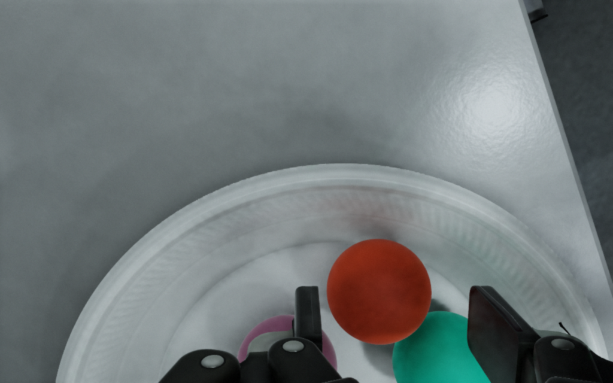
[request] the camera and the point at (258, 182) less than 10 cm apart?
a) Yes b) No
[reply] b
[request] what depth is the red ball near (366, 291) at
a) 17.6 cm b) 11.9 cm
[reply] a
[request] Range to the point at (167, 368)?
a) 45.0 cm b) 22.0 cm c) 5.3 cm d) 10.8 cm
[reply] b
[request] Please estimate how far the red ball near (366, 291) lies from the point at (258, 182).
a) 3.8 cm b) 7.7 cm c) 5.4 cm d) 2.7 cm
[reply] c
[request] What's the range from the camera to the point at (457, 234)?
a) 19.4 cm b) 44.4 cm c) 29.4 cm
[reply] a
[request] What's the camera's distance to the point at (127, 319)?
a) 39.0 cm b) 19.6 cm c) 5.0 cm d) 9.9 cm
[reply] b
